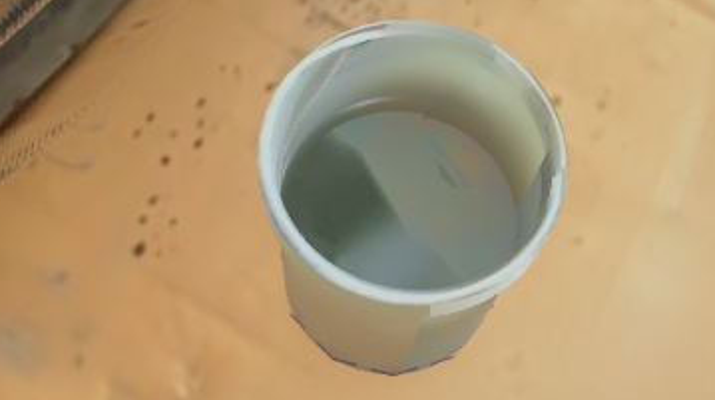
For this image, determine the depth of the white bucket. (in mm)
Answer: 678 mm
What would you say the width of the white bucket is, in mm?
Answer: 120 mm
